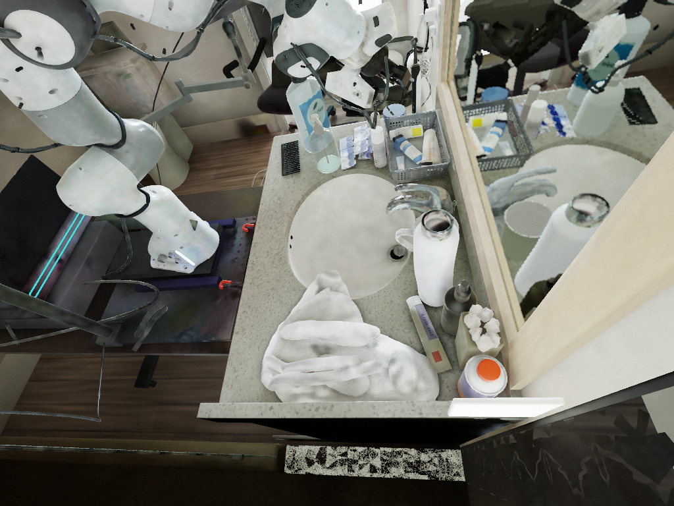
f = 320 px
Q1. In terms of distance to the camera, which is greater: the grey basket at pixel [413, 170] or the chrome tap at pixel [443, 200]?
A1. the grey basket

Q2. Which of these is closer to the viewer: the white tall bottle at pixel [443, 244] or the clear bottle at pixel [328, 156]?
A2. the white tall bottle

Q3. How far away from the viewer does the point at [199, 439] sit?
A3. approx. 1.526 m

